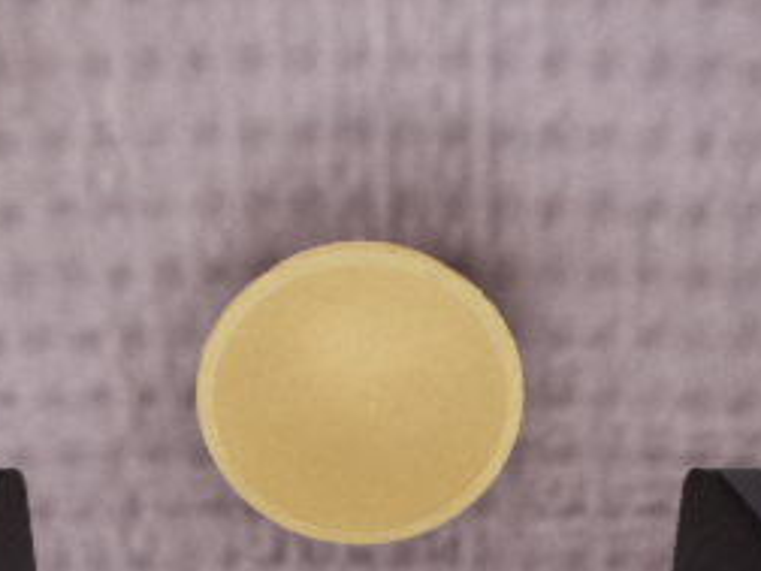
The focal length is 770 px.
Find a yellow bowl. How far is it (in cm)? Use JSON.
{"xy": [369, 376], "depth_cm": 13.4}
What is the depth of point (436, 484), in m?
0.125
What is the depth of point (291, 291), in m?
0.127
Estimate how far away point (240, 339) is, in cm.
12.4
